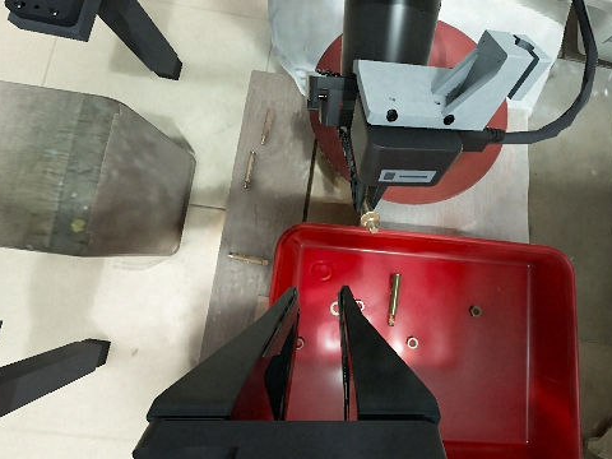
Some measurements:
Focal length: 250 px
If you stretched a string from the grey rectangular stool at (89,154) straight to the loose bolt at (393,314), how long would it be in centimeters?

It's about 39.9 cm.

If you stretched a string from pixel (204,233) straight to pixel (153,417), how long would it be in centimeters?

It's about 46.4 cm.

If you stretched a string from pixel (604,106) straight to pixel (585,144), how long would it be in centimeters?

It's about 8.7 cm.

